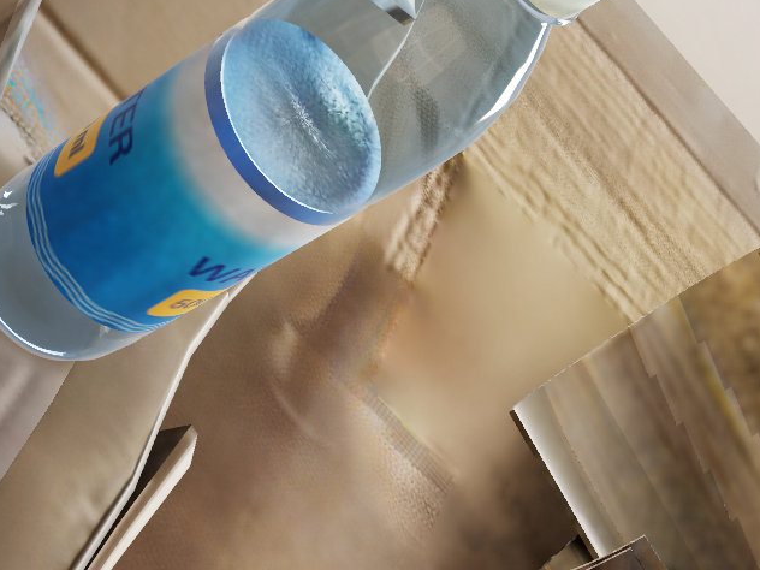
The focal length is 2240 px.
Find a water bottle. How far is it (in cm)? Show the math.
Location: (191, 190)
Edge pixels: (210, 42), (325, 233)
Apparent size = √((325 - 210)² + (233 - 42)²) = 223 px
Real size ≈ 6.2 cm
Depth = focal length · real size / apparent size = 2240 · 6.2 / 223 = 62.3 cm
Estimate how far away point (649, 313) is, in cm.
101.1
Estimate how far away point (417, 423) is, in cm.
89.7
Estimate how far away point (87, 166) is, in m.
0.642
